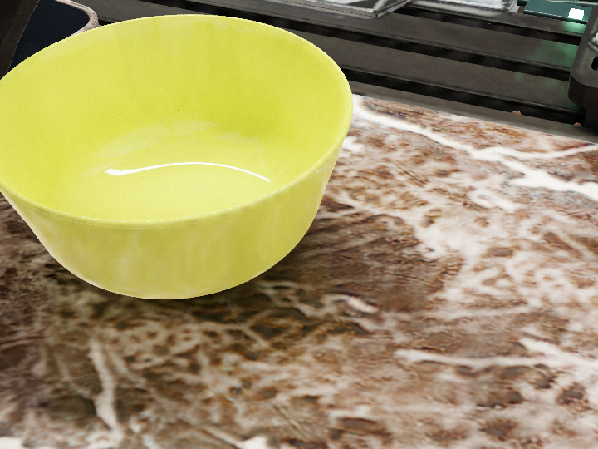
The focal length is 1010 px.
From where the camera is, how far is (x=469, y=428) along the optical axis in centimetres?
28.0

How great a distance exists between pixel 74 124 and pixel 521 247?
0.16m

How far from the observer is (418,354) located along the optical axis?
0.30m

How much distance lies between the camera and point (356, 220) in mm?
350

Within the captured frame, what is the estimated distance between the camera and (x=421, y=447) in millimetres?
276

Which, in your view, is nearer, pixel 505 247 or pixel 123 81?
pixel 505 247

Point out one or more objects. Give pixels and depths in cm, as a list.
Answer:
- lime green bowl [188,112]: 36.9 cm

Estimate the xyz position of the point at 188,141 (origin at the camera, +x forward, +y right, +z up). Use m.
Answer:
(0.370, -0.040, 0.030)

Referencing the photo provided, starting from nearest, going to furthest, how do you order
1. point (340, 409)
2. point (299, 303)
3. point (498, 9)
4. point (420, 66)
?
point (340, 409) < point (299, 303) < point (420, 66) < point (498, 9)

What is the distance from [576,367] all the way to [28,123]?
19.0 centimetres

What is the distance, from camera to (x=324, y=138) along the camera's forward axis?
0.33 meters

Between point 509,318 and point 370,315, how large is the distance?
4.3cm

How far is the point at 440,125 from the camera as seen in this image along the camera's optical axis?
392mm

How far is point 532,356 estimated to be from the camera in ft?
0.98

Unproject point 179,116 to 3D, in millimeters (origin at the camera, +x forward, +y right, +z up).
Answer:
(369, -43, 39)

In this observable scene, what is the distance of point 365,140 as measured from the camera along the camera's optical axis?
0.39 m

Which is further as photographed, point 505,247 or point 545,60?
point 545,60

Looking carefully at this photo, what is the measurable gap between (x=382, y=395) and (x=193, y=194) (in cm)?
10.6
